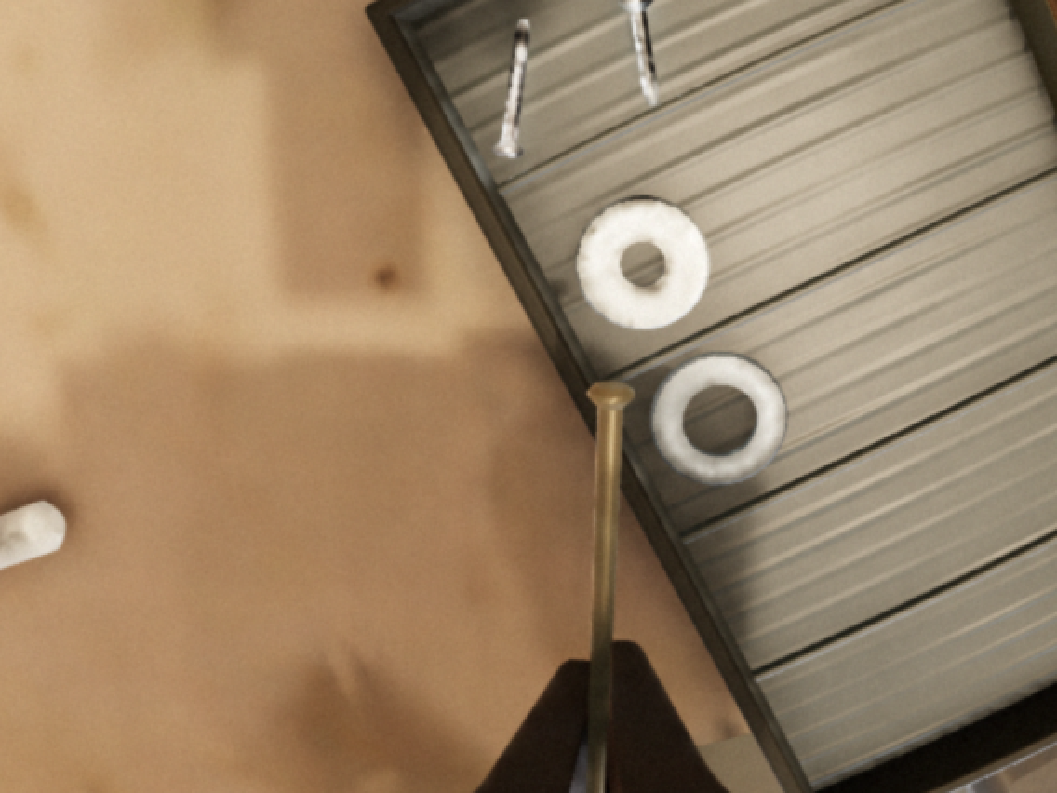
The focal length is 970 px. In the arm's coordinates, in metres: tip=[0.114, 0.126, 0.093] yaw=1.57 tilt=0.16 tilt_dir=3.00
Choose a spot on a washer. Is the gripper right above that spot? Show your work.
Washer: at (682, 278)
Where the gripper would land: (601, 537)
Error right in the image ≈ 0.010 m
Error up in the image ≈ 0.043 m
Image right, in the arm's axes = (cos(yaw), sin(yaw)) = (cos(1.57), sin(1.57)) = (0.001, 1.000)
Image up, in the arm's axes = (-sin(yaw), cos(yaw)) = (-1.000, 0.001)
Move = error right · image right + error up · image up = 0.010 · (0.001, 1.000) + 0.043 · (-1.000, 0.001) = (-0.043, 0.010) m
New position = tip + move = (0.114, 0.126) + (-0.043, 0.010) = (0.071, 0.136) m
Distance to move = √((-0.043)² + 0.010²) = 0.044 m
Lined up (within 0.02 m)? 0.044 ≥ 0.02, so no
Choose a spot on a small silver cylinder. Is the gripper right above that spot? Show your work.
Small silver cylinder: at (47, 522)
Where the gripper would land: (601, 537)
Error right in the image ≈ -0.094 m
Error up in the image ≈ 0.001 m
Image right, in the arm's axes = (cos(yaw), sin(yaw)) = (cos(1.57), sin(1.57)) = (0.001, 1.000)
Image up, in the arm's axes = (-sin(yaw), cos(yaw)) = (-1.000, 0.001)
Move = error right · image right + error up · image up = -0.094 · (0.001, 1.000) + 0.001 · (-1.000, 0.001) = (-0.001, -0.094) m
New position = tip + move = (0.114, 0.126) + (-0.001, -0.094) = (0.113, 0.032) m
Distance to move = √((-0.001)² + (-0.094)²) = 0.094 m
Lined up (within 0.02 m)? 0.094 ≥ 0.02, so no
